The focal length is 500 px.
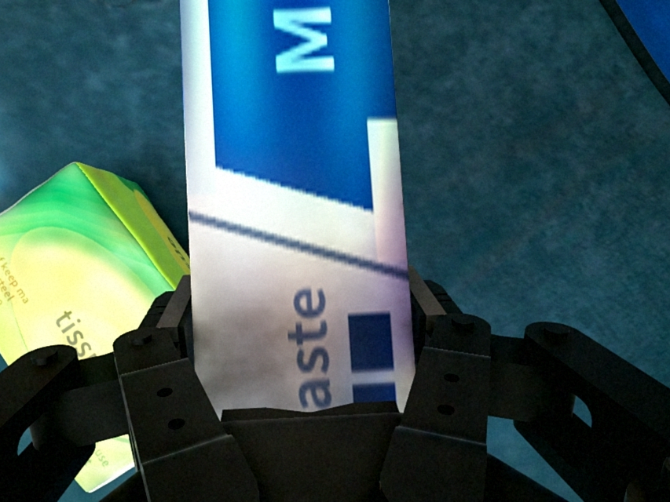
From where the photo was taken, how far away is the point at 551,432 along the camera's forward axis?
109 millimetres

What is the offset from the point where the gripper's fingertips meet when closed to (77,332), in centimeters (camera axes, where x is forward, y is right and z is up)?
(6.9, -10.7, -2.2)

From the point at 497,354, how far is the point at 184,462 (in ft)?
0.240

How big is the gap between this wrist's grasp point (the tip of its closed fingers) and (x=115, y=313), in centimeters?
11.4

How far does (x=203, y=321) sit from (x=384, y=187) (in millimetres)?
55

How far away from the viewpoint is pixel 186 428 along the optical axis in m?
0.072

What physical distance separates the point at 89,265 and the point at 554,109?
27.2cm

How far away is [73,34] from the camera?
0.288m

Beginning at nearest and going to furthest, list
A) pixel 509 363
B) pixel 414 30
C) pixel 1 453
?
pixel 1 453, pixel 509 363, pixel 414 30

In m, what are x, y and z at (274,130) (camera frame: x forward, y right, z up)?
(0.122, -0.015, 0.030)

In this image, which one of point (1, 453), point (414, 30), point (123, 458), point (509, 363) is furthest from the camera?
point (414, 30)

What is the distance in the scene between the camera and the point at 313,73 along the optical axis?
12.3 centimetres

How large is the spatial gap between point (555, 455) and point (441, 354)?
3.6 cm

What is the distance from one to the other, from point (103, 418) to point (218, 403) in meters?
0.027

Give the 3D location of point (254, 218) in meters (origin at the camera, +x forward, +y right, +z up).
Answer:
(0.121, -0.020, 0.008)

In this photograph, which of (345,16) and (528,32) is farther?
(528,32)

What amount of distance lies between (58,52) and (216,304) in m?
0.252

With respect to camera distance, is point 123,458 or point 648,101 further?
point 648,101

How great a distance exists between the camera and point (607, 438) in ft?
0.294

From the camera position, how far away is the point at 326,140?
0.403 ft

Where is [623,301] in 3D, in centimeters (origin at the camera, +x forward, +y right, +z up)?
(30.8, 17.2, -3.0)

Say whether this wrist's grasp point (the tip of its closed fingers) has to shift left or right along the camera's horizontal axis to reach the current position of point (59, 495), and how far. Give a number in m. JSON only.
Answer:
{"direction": "left", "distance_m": 0.043}

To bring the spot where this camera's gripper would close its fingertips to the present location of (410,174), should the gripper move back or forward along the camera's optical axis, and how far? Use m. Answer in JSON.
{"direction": "forward", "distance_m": 0.147}

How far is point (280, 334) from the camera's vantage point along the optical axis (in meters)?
0.121

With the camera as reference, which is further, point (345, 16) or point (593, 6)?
point (593, 6)

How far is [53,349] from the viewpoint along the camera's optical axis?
0.100m

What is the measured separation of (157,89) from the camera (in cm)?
29.1
